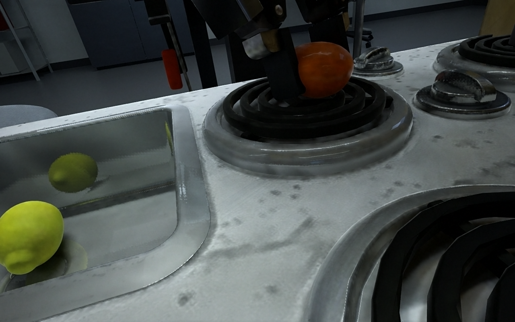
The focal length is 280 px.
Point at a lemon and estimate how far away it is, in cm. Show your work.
Position in the image: (27, 224)
Opposite edges: (31, 200), (31, 270)
Apparent size = 270 − 200 = 70 px
Physical size ≈ 4.8 cm
Distance = focal length × physical size / apparent size = 280 × 4.8 / 70 = 19.2 cm
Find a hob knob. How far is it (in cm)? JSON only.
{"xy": [449, 87], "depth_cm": 18.1}
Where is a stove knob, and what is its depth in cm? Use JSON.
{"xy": [378, 60], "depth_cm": 25.1}
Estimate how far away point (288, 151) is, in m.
0.136
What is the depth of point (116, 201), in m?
0.251
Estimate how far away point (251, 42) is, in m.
0.149
